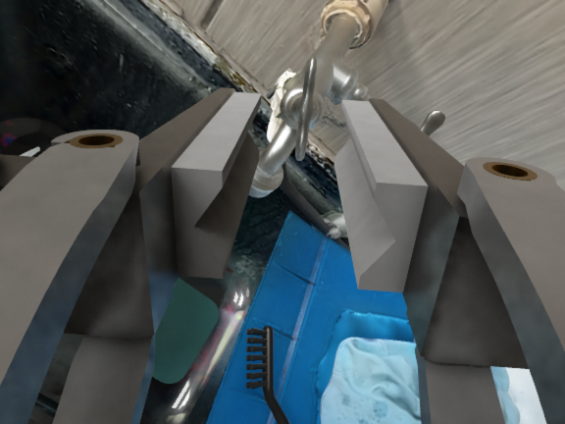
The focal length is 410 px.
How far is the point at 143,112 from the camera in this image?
0.452m

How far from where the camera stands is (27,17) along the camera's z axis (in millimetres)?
407

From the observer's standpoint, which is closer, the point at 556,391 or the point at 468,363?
the point at 556,391

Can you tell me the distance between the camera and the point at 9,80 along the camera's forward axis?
1.525ft

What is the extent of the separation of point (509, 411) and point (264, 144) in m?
0.324

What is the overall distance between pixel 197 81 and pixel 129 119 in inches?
4.53

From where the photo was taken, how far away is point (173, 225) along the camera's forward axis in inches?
2.49

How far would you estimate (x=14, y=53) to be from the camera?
439 millimetres

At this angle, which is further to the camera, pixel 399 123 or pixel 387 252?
pixel 399 123

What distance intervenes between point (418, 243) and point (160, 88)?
0.401 meters

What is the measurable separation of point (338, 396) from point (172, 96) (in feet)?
1.037

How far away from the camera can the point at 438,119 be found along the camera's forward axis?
22.8 centimetres

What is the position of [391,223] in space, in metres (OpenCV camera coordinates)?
(0.017, 0.002, 0.062)

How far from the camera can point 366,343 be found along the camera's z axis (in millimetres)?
297

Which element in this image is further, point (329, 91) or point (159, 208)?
point (329, 91)

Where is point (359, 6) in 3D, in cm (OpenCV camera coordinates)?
(4.5, -12.0, 23.7)

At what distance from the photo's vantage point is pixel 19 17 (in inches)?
15.99
